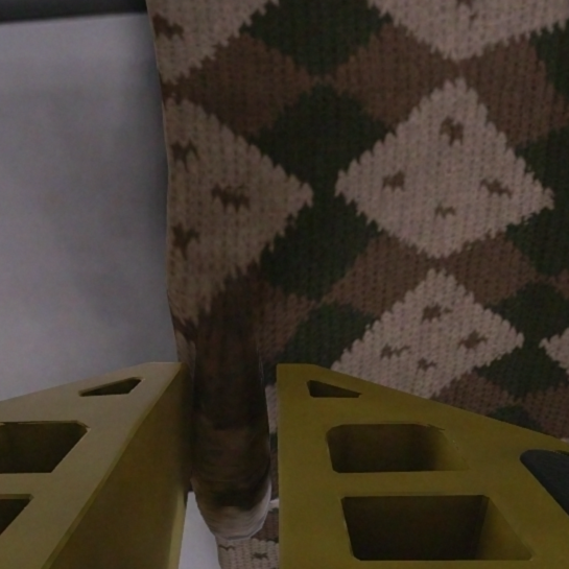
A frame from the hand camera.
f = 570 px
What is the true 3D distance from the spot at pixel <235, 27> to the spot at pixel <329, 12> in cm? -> About 1.2 centimetres
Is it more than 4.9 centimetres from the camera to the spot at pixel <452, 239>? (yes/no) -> Yes
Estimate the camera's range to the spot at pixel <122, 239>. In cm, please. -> About 9.9 centimetres
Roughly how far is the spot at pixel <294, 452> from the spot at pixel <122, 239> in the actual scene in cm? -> About 6.2 centimetres
